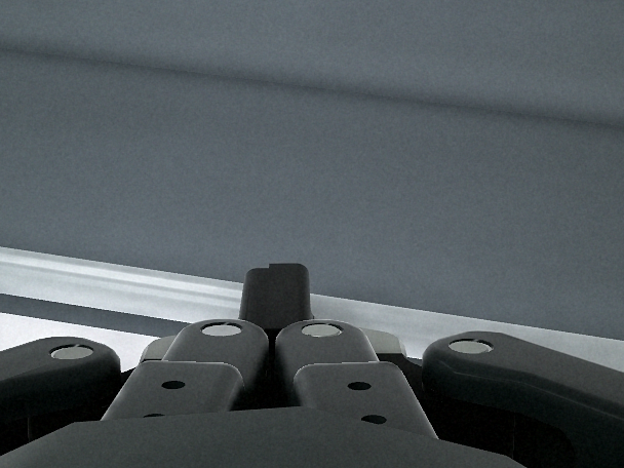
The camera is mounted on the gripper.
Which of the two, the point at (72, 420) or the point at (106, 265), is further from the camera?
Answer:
The point at (106, 265)
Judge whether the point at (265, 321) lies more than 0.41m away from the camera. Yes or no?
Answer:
No
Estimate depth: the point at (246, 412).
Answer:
0.072m
